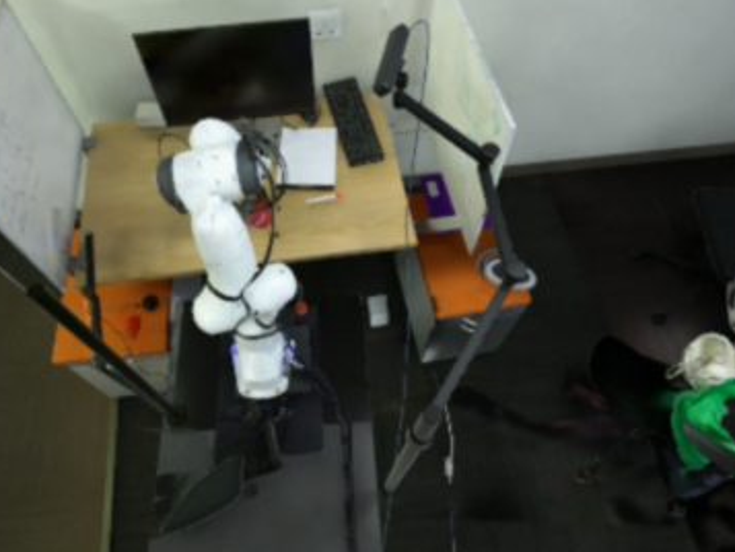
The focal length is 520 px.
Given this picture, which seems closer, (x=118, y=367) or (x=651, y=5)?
(x=118, y=367)

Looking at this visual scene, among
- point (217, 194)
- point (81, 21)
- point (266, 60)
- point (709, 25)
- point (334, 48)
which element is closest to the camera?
point (217, 194)

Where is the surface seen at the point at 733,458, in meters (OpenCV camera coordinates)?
(1.050, 0.524, 1.558)

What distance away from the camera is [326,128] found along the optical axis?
2.018m

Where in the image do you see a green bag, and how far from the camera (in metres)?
(725,402), 1.566 metres

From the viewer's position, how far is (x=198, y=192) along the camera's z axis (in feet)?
3.293

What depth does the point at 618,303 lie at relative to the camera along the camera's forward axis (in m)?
2.560

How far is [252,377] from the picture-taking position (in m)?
1.419

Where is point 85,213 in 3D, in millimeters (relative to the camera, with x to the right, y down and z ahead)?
(-1012, -225, 1808)

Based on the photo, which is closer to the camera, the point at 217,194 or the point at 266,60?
the point at 217,194

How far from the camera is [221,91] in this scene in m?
1.711

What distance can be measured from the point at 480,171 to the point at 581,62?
157.1 centimetres

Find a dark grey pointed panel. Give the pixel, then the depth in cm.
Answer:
(200, 501), 128.1 cm

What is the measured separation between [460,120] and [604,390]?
1062 mm

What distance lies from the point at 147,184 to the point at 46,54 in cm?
59.0

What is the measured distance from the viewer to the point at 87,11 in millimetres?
1727

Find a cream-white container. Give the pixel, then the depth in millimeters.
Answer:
(701,369), 1786 millimeters

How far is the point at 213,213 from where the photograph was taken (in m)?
0.998

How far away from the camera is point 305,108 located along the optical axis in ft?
5.983

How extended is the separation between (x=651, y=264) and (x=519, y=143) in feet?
2.915
